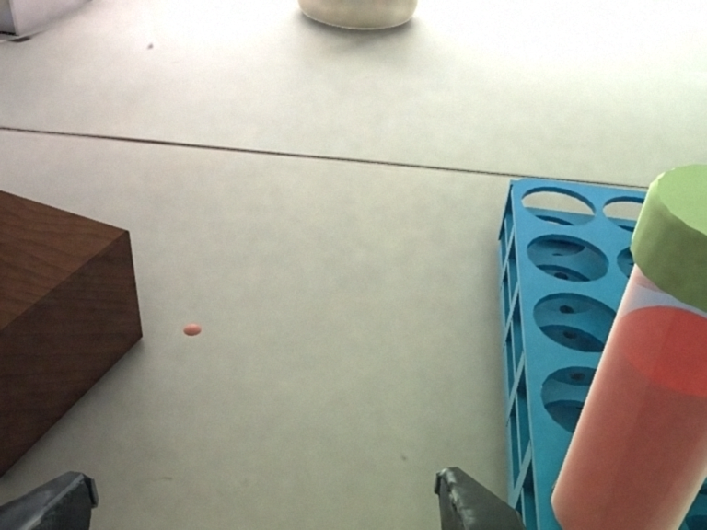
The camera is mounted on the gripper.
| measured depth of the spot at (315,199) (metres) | 0.353 |
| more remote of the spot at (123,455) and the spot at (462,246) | spot at (462,246) |
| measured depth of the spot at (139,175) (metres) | 0.360 |
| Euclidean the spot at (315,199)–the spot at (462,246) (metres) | 0.073 |
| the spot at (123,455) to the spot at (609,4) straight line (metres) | 0.582 |
